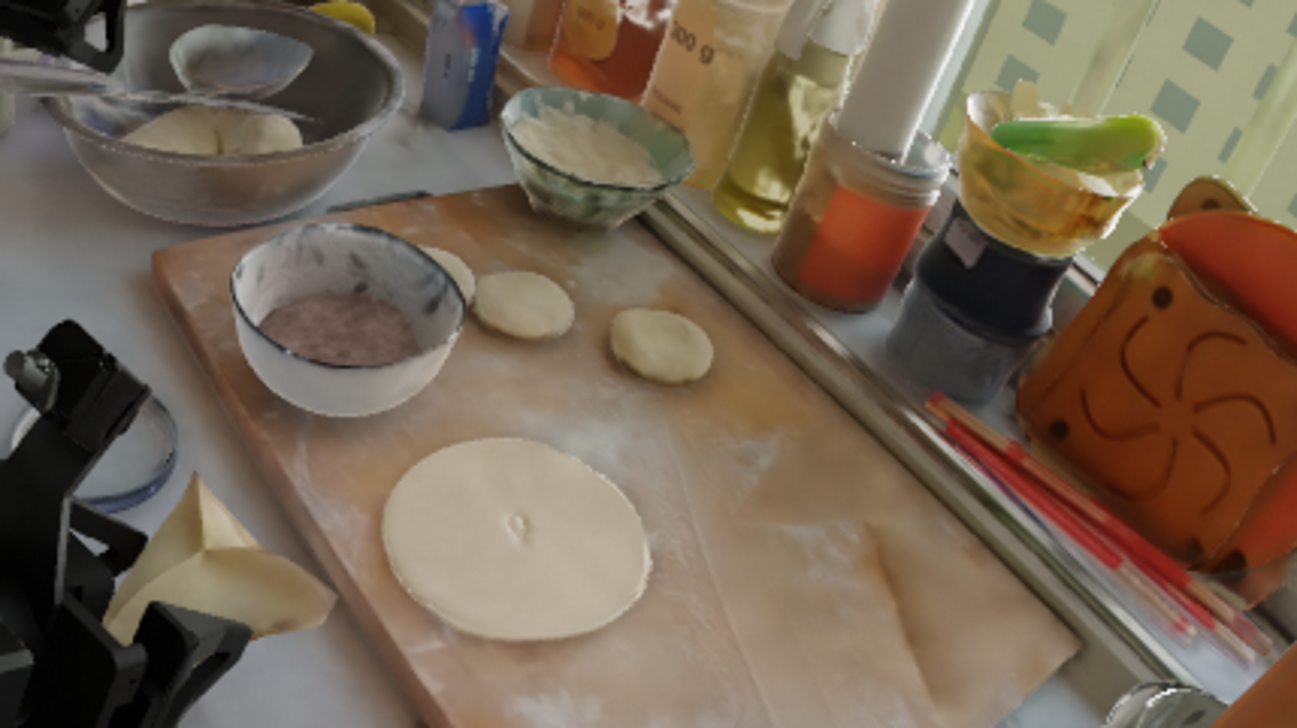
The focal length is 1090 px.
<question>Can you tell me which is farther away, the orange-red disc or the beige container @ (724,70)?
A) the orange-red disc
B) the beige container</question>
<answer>B</answer>
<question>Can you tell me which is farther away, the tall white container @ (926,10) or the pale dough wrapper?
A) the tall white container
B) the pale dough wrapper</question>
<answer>A</answer>
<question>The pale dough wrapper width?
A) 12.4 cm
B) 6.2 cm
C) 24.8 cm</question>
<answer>A</answer>
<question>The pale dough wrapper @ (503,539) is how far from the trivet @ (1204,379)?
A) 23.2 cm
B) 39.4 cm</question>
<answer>B</answer>
